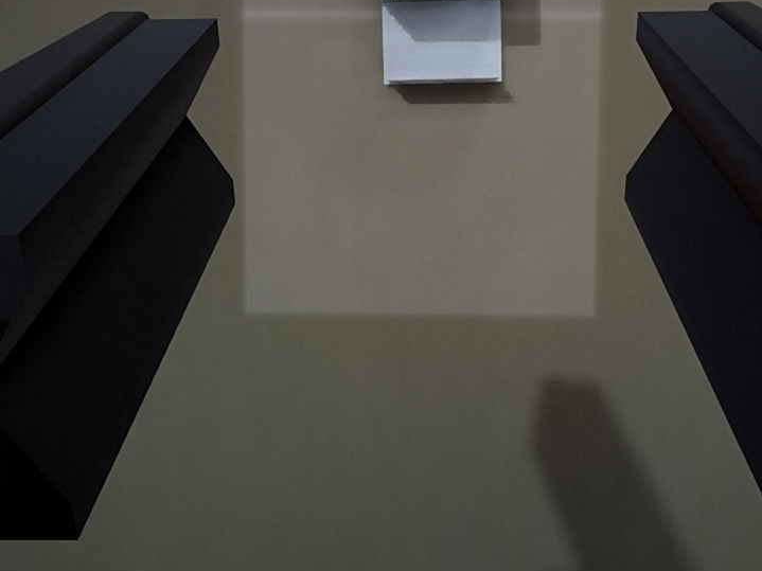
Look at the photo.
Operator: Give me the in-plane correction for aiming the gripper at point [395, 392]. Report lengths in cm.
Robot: 0.8 centimeters to the left and 11.0 centimeters down, roughly.
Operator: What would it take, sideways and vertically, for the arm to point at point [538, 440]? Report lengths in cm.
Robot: Just 2.9 centimeters to the right and 12.1 centimeters down.
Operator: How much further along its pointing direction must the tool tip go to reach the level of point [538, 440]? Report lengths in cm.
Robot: That'd be 10.0 centimeters.
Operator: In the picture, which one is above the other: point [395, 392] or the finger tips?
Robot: The finger tips appear above point [395, 392] in the picture.
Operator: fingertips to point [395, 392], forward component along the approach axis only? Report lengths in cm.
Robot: Approximately 10.3 centimeters.
